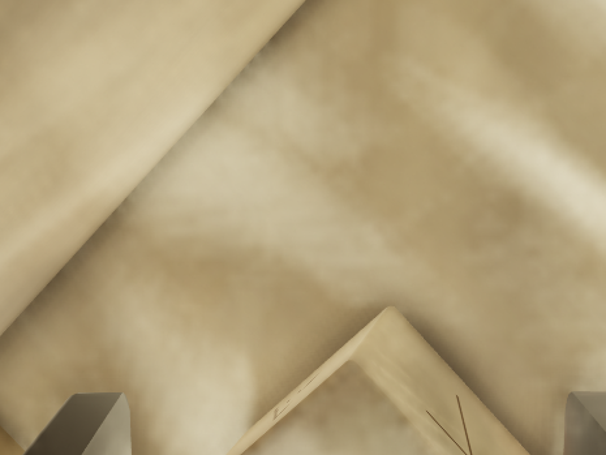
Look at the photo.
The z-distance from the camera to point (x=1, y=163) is 10.7 centimetres.
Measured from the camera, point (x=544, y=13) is 14.8 centimetres away.
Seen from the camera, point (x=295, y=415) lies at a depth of 13.2 centimetres.
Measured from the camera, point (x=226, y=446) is 16.7 centimetres away.
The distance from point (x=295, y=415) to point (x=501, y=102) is 5.0 centimetres.
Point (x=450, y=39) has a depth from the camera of 15.1 centimetres.
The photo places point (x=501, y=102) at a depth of 15.1 centimetres.
